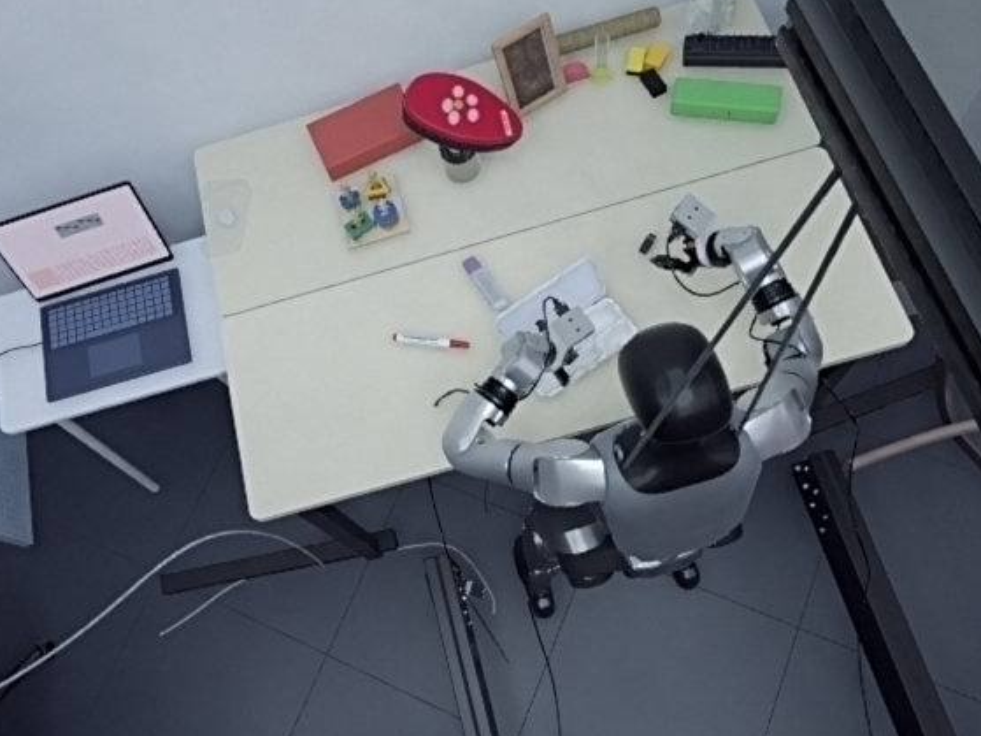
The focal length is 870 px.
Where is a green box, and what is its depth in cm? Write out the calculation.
Location: (704, 92)
Opposite edges: (672, 96), (780, 105)
Size in the image = √((780 − 672)² + (105 − 96)²) = 108 px
True size ≈ 18.9 cm
Depth = focal length × true size ÷ size in the image = 870 × 18.9 ÷ 108 = 152.2 cm
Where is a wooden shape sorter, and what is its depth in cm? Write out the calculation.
Location: (371, 239)
Opposite edges: (338, 216), (399, 199)
Size in the image = √((399 − 338)² + (216 − 199)²) = 63 px
True size ≈ 12.0 cm
Depth = focal length × true size ÷ size in the image = 870 × 12.0 ÷ 63 = 165.7 cm
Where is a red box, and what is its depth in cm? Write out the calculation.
Location: (362, 129)
Opposite edges: (352, 103), (378, 161)
Size in the image = √((378 − 352)² + (161 − 103)²) = 64 px
True size ≈ 12.4 cm
Depth = focal length × true size ÷ size in the image = 870 × 12.4 ÷ 64 = 168.6 cm
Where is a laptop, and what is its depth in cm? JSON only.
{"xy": [74, 360], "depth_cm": 179.5}
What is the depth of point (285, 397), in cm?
155.9
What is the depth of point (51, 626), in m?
2.283
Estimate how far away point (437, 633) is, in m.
2.132
